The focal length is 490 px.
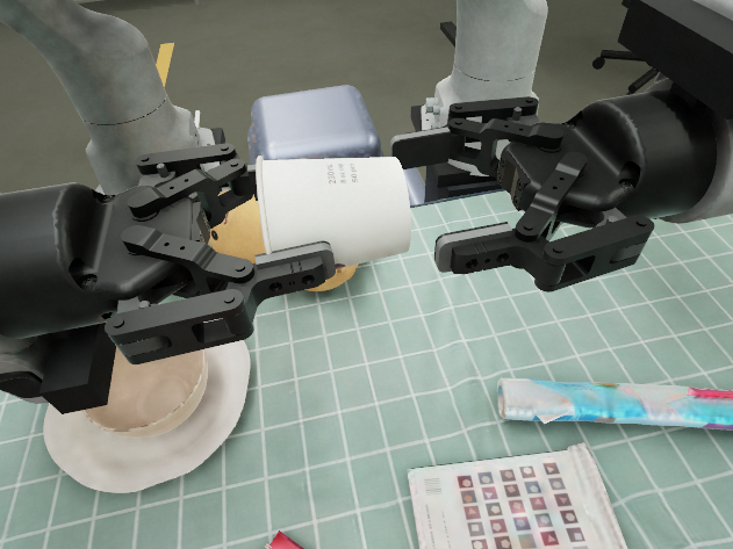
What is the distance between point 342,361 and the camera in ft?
1.769

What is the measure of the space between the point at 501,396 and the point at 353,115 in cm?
53.5

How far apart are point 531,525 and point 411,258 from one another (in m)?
0.332

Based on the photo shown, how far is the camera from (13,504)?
0.454 metres

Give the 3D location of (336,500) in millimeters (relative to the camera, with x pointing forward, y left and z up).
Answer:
(444, 27, -204)

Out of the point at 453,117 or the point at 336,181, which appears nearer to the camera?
the point at 336,181

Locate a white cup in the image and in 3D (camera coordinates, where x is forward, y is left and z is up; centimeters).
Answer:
(366, 214), at (24.5, 0.0, 3.1)

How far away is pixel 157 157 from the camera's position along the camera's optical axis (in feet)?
0.963

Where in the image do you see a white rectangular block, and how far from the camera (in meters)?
(483, 512), 0.421 meters

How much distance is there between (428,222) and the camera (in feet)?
2.236

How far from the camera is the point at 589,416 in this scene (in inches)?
18.17

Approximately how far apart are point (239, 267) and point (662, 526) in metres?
0.419

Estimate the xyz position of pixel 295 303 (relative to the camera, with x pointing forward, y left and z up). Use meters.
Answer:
(0.596, 0.087, -0.035)

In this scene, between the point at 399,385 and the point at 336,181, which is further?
the point at 399,385

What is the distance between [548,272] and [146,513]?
41.5 cm

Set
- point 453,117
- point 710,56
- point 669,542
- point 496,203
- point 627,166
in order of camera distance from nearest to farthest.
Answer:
point 710,56 → point 627,166 → point 453,117 → point 669,542 → point 496,203

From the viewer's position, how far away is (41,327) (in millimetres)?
240

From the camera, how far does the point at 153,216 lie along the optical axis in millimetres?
258

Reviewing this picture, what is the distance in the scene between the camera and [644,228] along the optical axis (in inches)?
9.28
